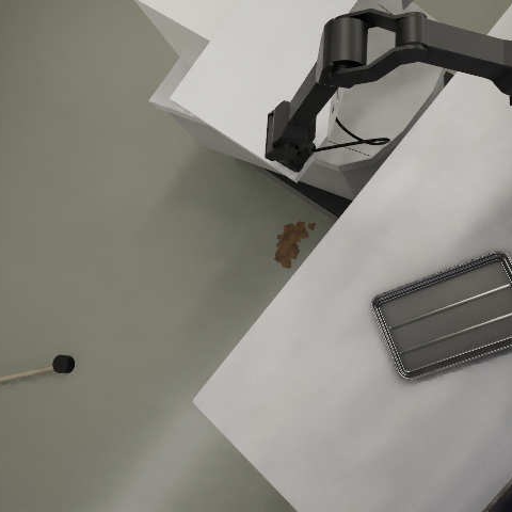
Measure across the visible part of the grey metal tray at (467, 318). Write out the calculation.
Real span ≈ 15.1 cm
Edge pixels: (440, 271), (473, 359)
Apparent span = √((473 - 440)² + (359 - 271)²) = 94 px
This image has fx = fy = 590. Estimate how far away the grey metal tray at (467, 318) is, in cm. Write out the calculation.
Distance from the camera = focal length · real span / apparent span = 590 · 15.1 / 94 = 94.8 cm
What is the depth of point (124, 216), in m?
2.29
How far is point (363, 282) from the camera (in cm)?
104.9
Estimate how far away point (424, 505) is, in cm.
94.1
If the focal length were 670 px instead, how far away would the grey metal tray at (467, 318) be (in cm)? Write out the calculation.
Distance from the camera = focal length · real span / apparent span = 670 · 15.1 / 94 = 107.6 cm
